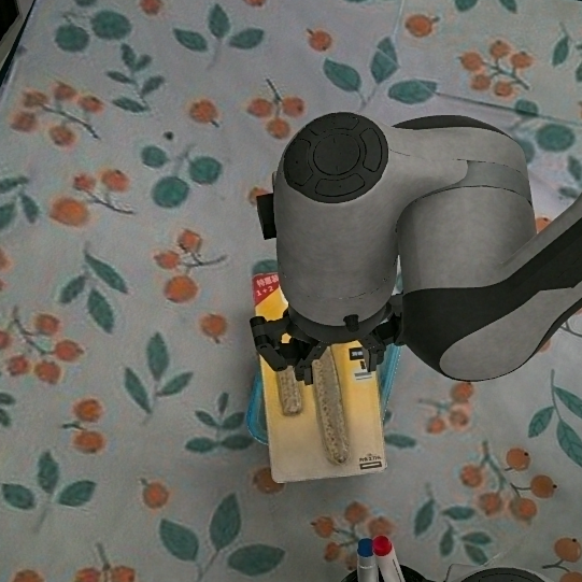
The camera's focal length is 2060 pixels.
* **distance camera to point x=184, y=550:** 175 cm.
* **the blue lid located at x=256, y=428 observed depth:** 175 cm.
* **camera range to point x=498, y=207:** 139 cm.
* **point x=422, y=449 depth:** 179 cm.
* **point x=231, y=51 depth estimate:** 197 cm.
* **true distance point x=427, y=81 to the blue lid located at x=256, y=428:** 41 cm.
